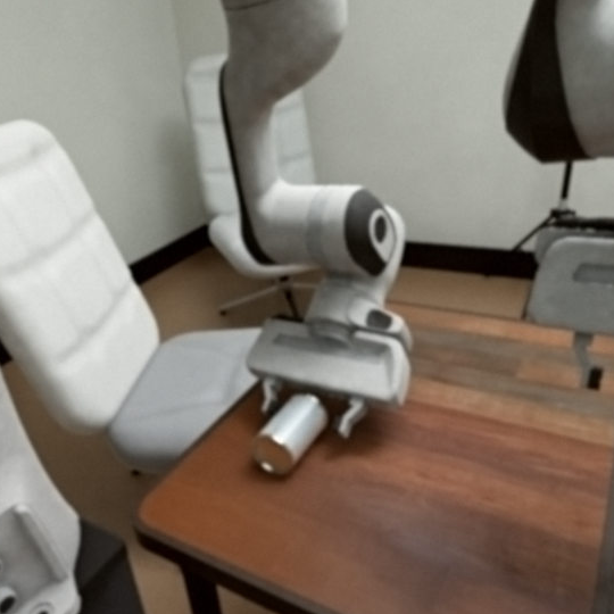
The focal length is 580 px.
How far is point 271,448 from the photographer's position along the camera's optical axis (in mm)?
636

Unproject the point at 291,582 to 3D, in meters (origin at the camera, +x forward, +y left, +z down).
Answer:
(0.514, 0.016, 0.254)

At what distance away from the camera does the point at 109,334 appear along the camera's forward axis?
1445 mm

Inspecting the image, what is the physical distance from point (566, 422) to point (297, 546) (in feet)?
1.19

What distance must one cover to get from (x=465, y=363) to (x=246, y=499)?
388 millimetres

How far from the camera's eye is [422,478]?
2.078 feet

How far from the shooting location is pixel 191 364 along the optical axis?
1544mm

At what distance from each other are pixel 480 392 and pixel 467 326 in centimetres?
18.3

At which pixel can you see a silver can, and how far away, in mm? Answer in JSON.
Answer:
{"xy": [281, 437], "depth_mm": 626}

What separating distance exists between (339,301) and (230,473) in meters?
0.24

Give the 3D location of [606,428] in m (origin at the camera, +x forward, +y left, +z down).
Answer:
(0.699, -0.338, 0.143)

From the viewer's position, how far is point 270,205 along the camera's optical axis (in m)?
0.69

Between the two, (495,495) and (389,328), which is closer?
(495,495)

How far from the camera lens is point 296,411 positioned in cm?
66.5

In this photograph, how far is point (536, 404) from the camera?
2.449 ft

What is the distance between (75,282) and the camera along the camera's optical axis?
1365 mm
